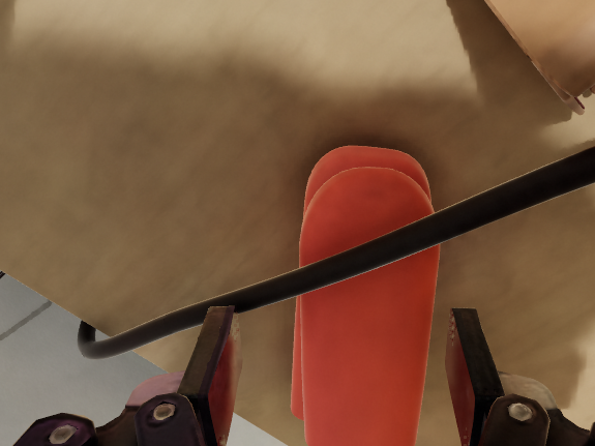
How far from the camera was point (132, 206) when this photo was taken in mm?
191

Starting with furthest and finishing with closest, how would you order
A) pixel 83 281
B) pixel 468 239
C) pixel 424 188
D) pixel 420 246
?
1. pixel 83 281
2. pixel 468 239
3. pixel 424 188
4. pixel 420 246

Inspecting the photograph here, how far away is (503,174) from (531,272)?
43 mm

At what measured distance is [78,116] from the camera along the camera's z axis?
17.4 cm

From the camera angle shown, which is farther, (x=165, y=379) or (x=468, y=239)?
(x=468, y=239)

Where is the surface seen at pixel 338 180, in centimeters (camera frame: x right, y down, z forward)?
(1.1, -1.0, 13.9)

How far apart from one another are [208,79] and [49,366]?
102.6 cm

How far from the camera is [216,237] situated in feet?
0.639

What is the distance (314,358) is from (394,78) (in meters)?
0.085

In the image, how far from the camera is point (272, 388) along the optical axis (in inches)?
9.39

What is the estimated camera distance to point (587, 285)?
191 mm

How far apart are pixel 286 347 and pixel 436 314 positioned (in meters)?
0.061

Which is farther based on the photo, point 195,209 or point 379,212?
point 195,209

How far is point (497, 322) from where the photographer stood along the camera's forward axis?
205mm

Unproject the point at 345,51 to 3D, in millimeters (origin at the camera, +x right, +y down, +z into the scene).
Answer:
(14, -47, 154)

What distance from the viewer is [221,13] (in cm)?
15.2

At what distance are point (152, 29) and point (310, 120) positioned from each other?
49mm

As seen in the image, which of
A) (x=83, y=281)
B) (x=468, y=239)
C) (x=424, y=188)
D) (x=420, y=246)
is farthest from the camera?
(x=83, y=281)

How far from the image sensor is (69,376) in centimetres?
106.4

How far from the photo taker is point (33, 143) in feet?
0.594

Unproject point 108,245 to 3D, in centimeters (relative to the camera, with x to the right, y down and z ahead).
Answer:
(-6.5, 0.8, 20.2)
